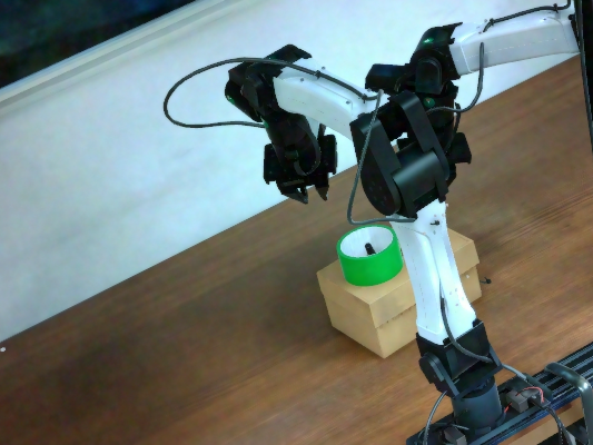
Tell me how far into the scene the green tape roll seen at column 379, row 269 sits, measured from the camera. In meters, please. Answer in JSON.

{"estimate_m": 2.27}

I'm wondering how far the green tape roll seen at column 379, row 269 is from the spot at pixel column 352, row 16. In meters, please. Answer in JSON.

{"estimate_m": 0.59}

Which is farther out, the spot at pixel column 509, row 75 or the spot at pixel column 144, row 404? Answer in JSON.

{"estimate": "spot at pixel column 509, row 75"}

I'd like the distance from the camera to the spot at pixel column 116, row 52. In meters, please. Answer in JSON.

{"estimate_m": 2.54}

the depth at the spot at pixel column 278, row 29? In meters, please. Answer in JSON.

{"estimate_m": 2.63}

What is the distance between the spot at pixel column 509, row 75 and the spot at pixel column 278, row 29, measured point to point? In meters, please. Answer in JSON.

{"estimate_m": 0.50}

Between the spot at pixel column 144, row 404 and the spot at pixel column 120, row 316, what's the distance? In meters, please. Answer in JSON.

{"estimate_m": 0.26}

